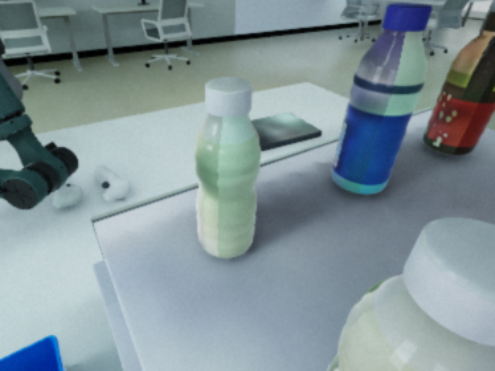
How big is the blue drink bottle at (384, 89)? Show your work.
True span ≈ 21.6 cm
Edge pixels: (348, 190), (416, 4)
Apparent span = √((416 − 348)² + (190 − 4)²) = 198 px
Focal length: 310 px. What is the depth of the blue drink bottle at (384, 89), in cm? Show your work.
Depth = focal length × true span / apparent span = 310 × 21.6 / 198 = 33.8 cm
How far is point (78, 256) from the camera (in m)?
0.54
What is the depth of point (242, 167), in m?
0.26
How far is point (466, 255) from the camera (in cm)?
10.2
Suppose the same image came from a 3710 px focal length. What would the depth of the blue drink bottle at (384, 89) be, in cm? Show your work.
Depth = focal length × true span / apparent span = 3710 × 21.6 / 198 = 404.7 cm
